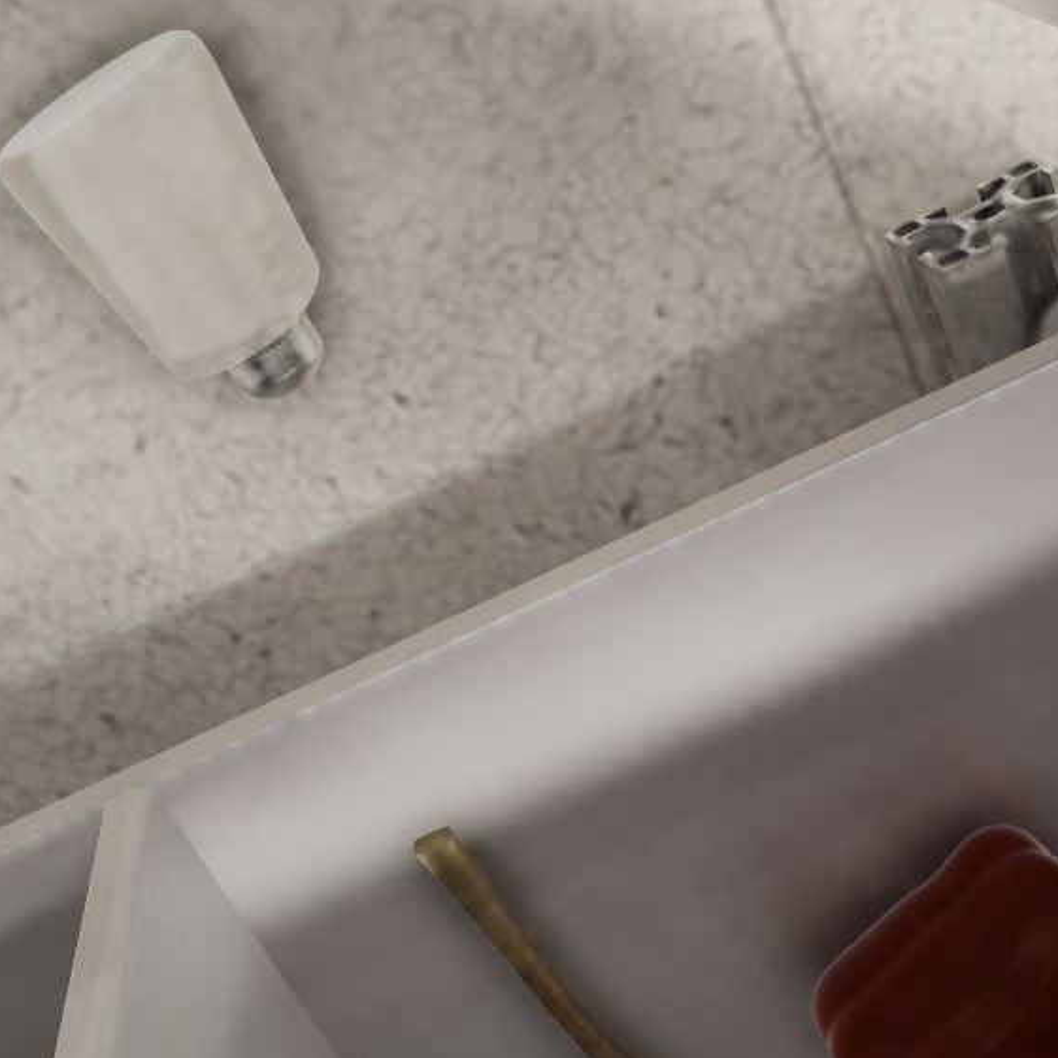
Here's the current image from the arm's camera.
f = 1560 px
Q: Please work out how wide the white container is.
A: It's about 4.4 centimeters across.
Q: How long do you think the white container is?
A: Somewhere around 7.6 centimeters.
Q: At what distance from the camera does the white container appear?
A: Approximately 30.3 centimeters.
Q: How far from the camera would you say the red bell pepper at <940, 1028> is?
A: Roughly 26.9 centimeters.
